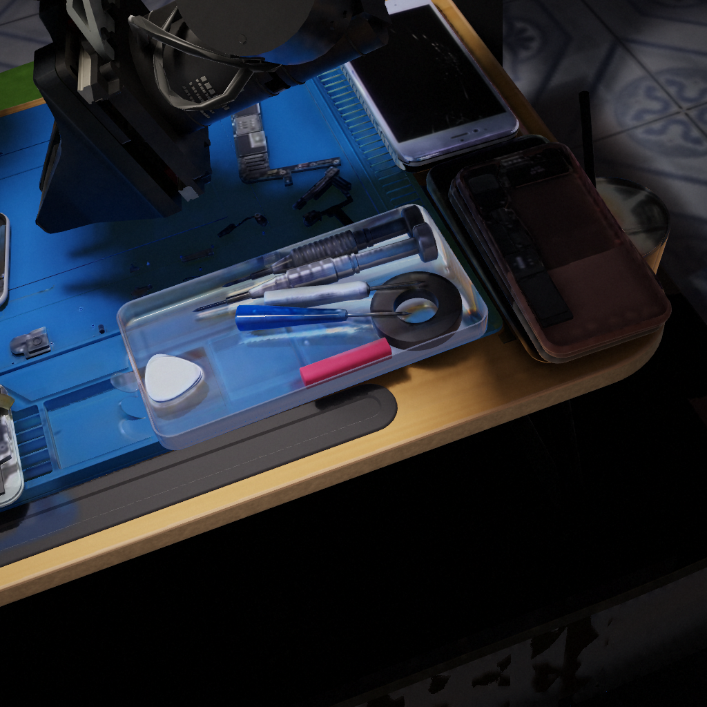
- the silver screwdriver located at column 405, row 226 depth from viewpoint (centimetres): 60
- more remote of the circuit board located at column 257, row 155 and the white pry pick located at column 178, row 380: circuit board
- the white handled screwdriver located at column 298, row 299/the spot at column 327, row 39 farther from lens: white handled screwdriver located at column 298, row 299
- the spot at column 85, row 285 depth from viewpoint (centimetres): 62
- the spot at column 185, row 247 z-depth (centimetres): 63
- viewer distance to the spot at column 48, row 114 (centimetres): 72
- the spot at column 332, row 482 distance to camera (centimetres): 54
- the spot at column 302, row 290 camera range (centimetres): 58
